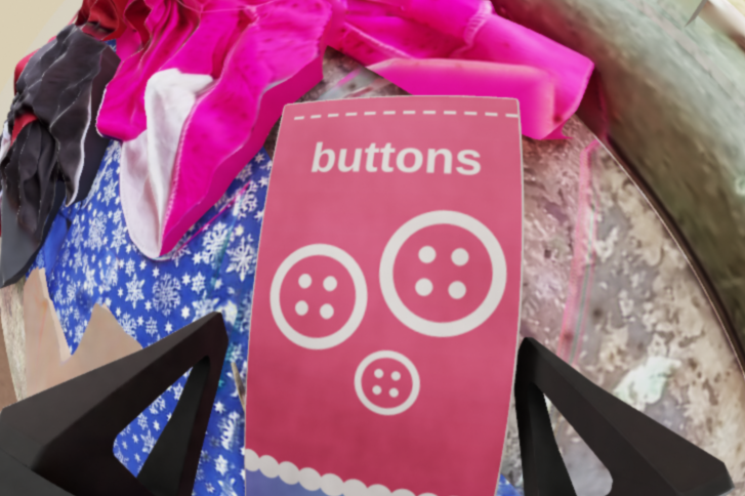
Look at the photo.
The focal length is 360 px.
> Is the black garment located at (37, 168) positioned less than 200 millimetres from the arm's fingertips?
no
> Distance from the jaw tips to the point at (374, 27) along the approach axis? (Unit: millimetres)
Roughly 147 millimetres ahead of the tips.
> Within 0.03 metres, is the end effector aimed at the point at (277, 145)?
no
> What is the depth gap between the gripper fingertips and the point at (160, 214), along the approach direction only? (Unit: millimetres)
96 millimetres.
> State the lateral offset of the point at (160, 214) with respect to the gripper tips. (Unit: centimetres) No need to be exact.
That's 14 centimetres to the left.
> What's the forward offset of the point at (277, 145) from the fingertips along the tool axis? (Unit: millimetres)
It's 49 millimetres.
